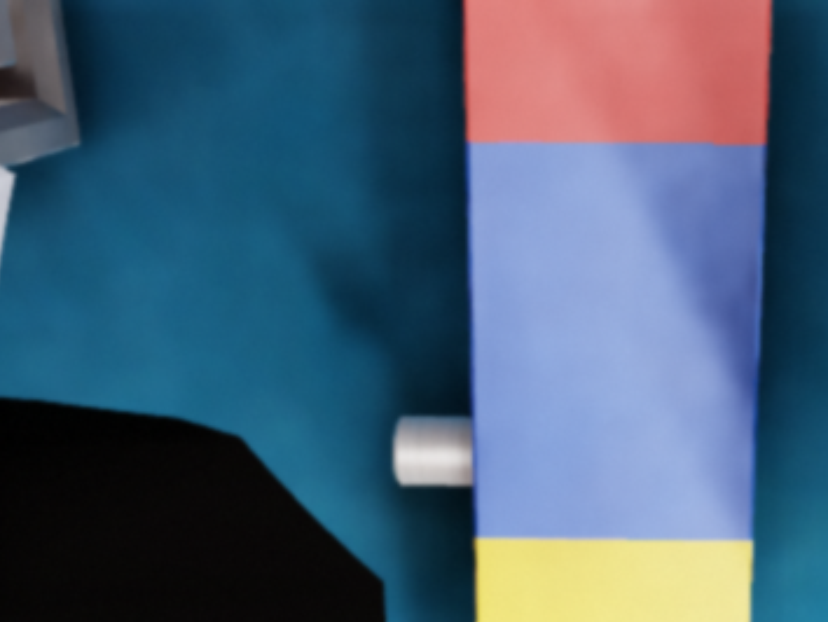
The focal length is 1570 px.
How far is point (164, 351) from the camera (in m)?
0.130
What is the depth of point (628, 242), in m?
0.106
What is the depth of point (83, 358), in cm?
13.0
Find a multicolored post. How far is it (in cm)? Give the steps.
Position in the image: (576, 136)
Edge pixels: (393, 459), (755, 472)
Apparent size = sqrt((755 - 393)^2 + (472 - 459)^2) = 362 px
Actual size ≈ 2.6 cm
Distance = focal length * actual size / apparent size = 1570 * 2.6 / 362 = 11.3 cm
